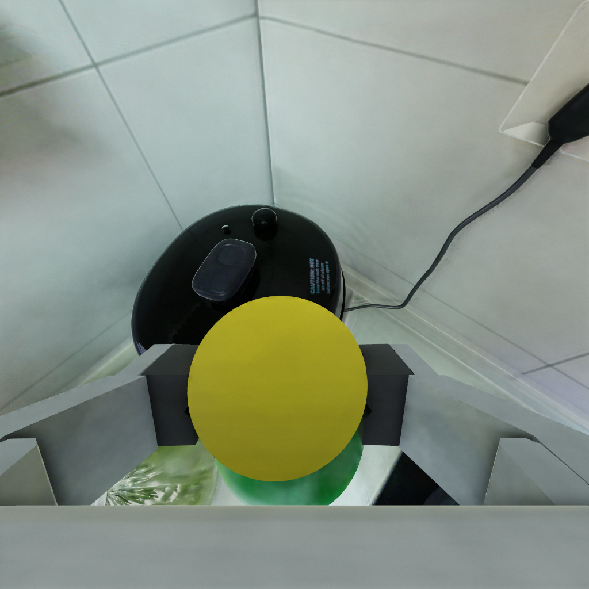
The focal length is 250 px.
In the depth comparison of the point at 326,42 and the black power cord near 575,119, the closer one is the black power cord near 575,119.
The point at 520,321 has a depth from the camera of 0.375 m.
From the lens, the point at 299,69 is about 0.344 m away.
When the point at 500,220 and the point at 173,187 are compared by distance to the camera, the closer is the point at 500,220.
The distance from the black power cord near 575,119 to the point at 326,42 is 0.270 m.
